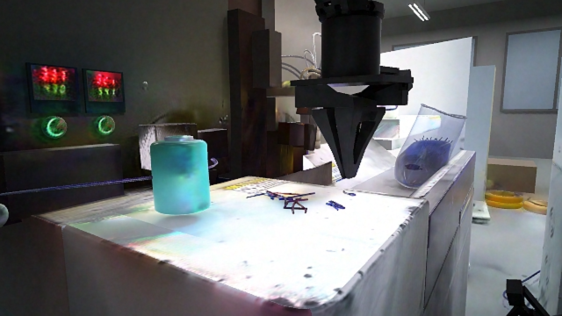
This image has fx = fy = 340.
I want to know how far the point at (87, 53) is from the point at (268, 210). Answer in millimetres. Looks like 264 millimetres.
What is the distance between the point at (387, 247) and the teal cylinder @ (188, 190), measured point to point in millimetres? The distance is about 176 millimetres.
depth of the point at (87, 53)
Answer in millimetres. Estimated at 370 millimetres.
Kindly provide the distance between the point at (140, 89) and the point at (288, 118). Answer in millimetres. Looks like 354 millimetres.
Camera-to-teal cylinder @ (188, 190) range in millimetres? Estimated at 304 millimetres.
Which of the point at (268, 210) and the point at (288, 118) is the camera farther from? The point at (288, 118).
